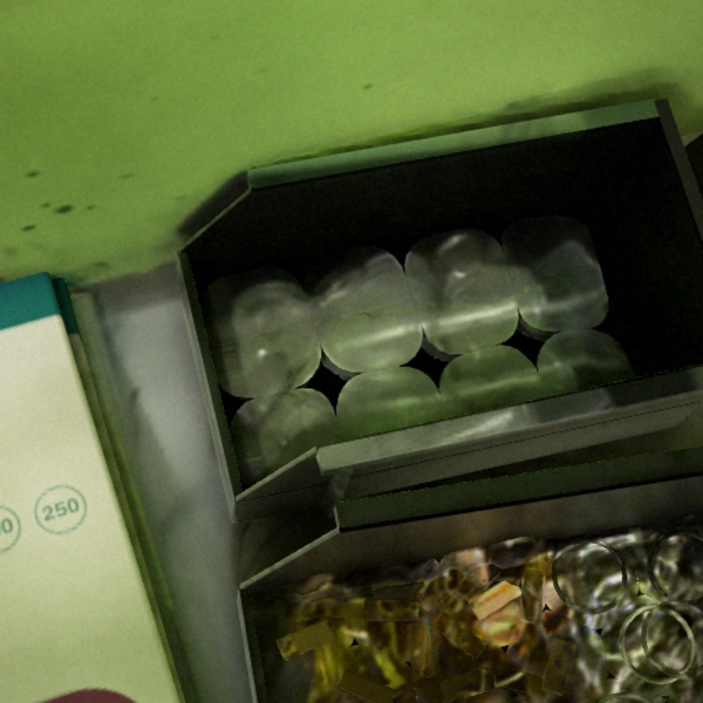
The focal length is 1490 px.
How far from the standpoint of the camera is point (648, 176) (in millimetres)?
644

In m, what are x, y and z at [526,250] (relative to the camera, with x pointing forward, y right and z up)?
(0.660, 0.078, 0.045)

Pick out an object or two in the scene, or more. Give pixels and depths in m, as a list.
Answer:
- black organizer bin (379, 529): 0.554 m

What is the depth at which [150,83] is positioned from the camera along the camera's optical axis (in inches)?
19.99

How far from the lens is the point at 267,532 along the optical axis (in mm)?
639

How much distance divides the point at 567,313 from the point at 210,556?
188 mm

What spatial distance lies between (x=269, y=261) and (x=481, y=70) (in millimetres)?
141

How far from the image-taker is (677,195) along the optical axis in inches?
24.39

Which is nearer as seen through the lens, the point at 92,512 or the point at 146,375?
the point at 92,512

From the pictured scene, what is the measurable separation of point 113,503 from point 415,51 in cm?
21.2

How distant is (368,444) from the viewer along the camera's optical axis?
1.844 ft

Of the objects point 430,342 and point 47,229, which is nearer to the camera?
point 47,229

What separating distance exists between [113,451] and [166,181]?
12.8cm

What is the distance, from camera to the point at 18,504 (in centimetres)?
58.9

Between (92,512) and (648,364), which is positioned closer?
(92,512)

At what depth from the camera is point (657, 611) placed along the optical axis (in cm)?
61.0

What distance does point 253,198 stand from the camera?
1.961 feet

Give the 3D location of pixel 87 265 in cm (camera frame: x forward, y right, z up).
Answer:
(63.5, -11.3, 3.7)
